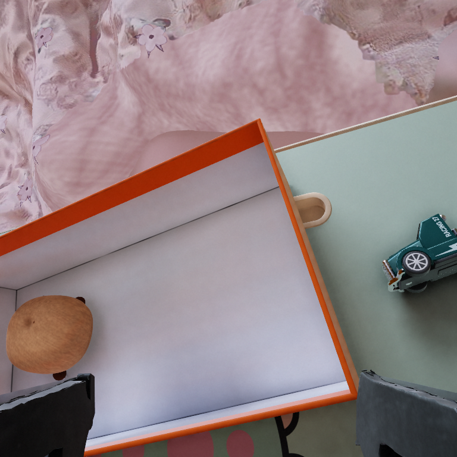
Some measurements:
forward distance from the fingertips along the gripper's pointing direction to the toy car at (414, 259) (cm): 8.7
gripper-frame vertical shift to the toy car at (414, 259) (cm): up 1.2
jaw tips to the brown plush toy at (41, 344) forward along the gripper's axis (cm): 13.7
tool tip to the surface at (252, 355) along axis (cm): 11.9
left/right shift for the brown plush toy at (41, 344) (cm): left 11.9
hand move to the surface at (359, 132) (cm): right 8.8, up 8.3, forward 15.9
